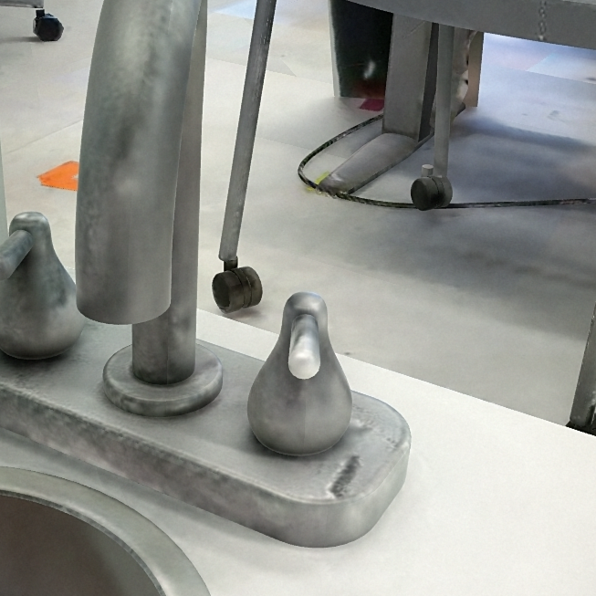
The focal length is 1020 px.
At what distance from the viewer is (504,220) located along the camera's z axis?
1.61 m

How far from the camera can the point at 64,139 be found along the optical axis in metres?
1.85

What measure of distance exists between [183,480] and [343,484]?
0.05 meters

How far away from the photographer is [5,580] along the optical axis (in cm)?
29.9

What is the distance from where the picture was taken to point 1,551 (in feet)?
0.98

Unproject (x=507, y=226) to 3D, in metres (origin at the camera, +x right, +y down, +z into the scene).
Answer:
(0.328, -0.111, 1.593)

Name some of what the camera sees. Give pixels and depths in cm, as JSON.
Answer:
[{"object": "tap knob", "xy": [22, 307], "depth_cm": 31.7}]

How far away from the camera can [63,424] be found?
30.3 cm

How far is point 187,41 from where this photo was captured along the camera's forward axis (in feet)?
0.66

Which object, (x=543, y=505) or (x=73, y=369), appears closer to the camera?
(x=543, y=505)

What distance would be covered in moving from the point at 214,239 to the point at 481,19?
66.8cm

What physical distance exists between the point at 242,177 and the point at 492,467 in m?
0.96

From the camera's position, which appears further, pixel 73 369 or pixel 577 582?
pixel 73 369

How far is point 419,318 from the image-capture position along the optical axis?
4.325 feet

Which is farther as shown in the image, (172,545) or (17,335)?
(17,335)

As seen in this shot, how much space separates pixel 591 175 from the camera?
1812 millimetres

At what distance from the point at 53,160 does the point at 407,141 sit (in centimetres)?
63.7

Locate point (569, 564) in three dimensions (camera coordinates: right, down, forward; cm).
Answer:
(7.4, 7.2, 27.5)
